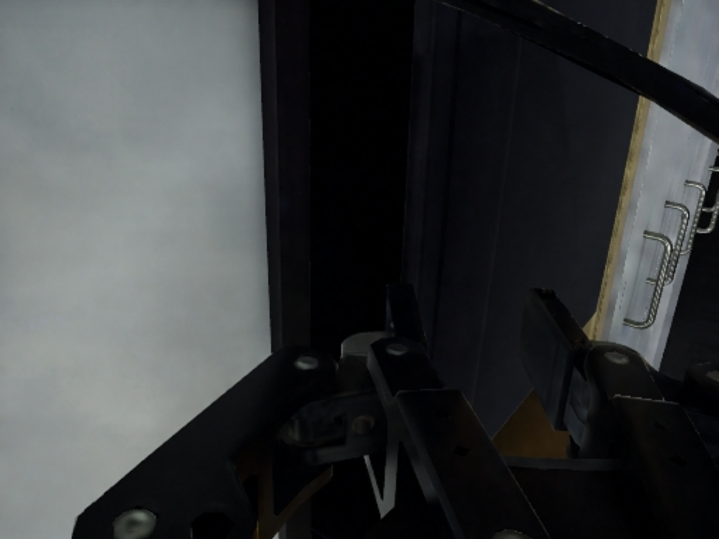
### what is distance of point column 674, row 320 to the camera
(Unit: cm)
about 134.8 centimetres

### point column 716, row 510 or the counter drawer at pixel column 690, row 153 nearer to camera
point column 716, row 510

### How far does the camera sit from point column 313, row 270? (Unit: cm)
about 57.3 centimetres

